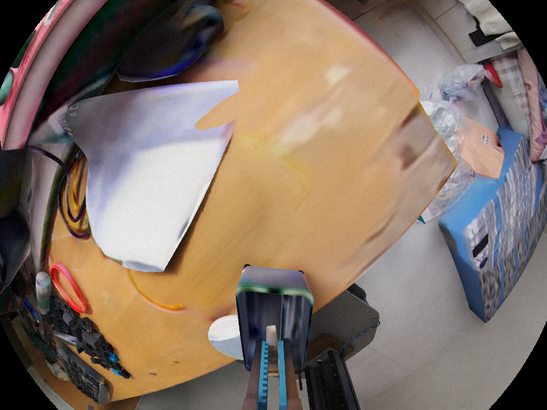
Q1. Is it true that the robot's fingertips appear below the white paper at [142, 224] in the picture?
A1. Yes.

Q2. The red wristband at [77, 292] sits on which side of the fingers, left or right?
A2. The red wristband at [77, 292] is positioned to the gripper's left.

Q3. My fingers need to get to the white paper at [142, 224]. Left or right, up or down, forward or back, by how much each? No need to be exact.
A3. Expressed in the hand's own frame, the displacement to the white paper at [142, 224] is 10 cm to the left, 8 cm up and 3 cm forward.

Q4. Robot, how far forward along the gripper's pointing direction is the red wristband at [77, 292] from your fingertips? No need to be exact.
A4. In the gripper's forward direction, the gap from the tips to the red wristband at [77, 292] measures 4 cm.

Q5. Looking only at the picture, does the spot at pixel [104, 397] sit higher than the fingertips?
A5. No.

